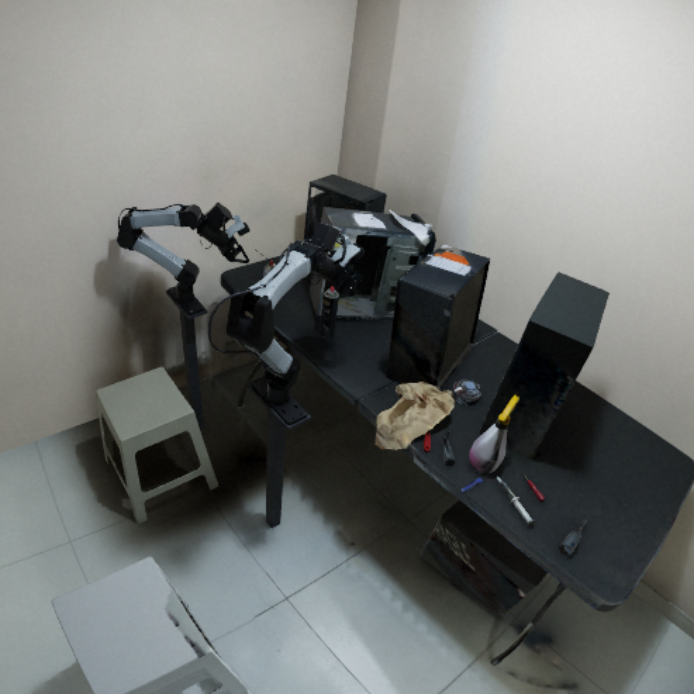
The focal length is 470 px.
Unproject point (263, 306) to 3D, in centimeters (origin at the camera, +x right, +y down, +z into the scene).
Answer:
(-17.4, -8.5, 96.2)

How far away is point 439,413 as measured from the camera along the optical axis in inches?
49.83

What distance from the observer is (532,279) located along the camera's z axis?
159.6cm

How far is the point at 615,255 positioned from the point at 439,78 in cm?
92.8

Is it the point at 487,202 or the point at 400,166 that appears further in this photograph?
the point at 400,166

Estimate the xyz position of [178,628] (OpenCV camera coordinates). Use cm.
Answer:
(-36.8, 64.2, 87.1)

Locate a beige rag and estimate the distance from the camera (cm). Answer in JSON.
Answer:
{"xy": [430, 407], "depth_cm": 127.3}

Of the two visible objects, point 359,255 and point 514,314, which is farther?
point 514,314

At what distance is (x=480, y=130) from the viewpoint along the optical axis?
5.002ft

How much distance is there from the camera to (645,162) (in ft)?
3.711

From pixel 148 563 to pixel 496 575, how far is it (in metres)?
1.128

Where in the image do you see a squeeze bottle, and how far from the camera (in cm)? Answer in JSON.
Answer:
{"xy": [484, 458], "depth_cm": 113.5}

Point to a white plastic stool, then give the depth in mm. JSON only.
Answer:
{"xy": [110, 613], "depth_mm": 858}

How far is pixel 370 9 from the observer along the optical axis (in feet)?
5.360

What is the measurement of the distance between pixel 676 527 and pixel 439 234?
152.7 centimetres

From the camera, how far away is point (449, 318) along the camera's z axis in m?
1.230

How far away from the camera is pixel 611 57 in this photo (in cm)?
106.4

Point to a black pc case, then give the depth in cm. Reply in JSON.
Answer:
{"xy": [425, 328], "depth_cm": 128.6}

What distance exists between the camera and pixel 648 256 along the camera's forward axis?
123.4 cm

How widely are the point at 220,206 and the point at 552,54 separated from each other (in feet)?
4.020
